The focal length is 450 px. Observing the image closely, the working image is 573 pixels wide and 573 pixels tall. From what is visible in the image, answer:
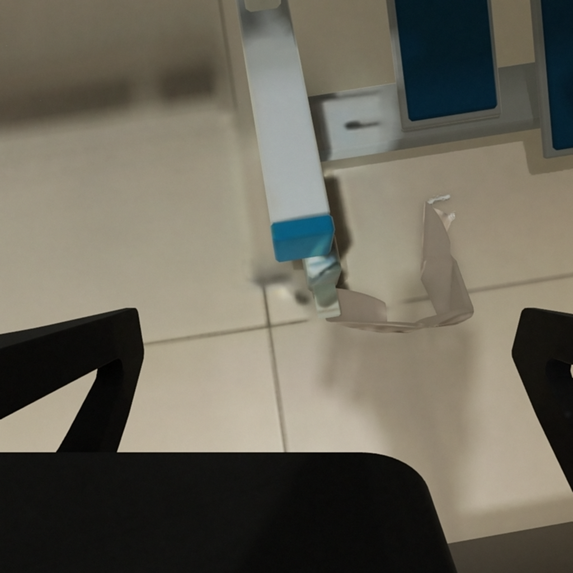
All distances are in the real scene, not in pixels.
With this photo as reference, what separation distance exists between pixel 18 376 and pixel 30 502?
0.040 metres

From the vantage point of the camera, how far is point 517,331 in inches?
4.49

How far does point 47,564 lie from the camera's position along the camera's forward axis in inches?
1.10

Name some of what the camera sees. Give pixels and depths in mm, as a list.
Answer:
- taupe fabric (361,308): 508 mm

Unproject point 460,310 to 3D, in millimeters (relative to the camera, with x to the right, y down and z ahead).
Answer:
(178, 24, 462)

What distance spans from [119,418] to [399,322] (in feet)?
1.244

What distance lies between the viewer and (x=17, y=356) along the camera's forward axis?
0.065 metres

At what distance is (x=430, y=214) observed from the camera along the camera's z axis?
0.539 m

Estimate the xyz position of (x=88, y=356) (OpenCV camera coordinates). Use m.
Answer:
(-0.038, 0.013, 0.086)

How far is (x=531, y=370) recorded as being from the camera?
10.7 centimetres

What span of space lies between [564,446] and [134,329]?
0.327ft

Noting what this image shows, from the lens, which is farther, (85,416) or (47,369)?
(85,416)

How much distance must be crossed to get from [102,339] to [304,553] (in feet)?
0.246

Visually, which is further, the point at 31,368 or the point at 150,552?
the point at 31,368

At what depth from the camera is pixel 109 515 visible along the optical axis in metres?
0.030

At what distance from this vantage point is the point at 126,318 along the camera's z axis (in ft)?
0.340

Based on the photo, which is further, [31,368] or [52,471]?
[31,368]

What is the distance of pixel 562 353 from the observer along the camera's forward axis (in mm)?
95
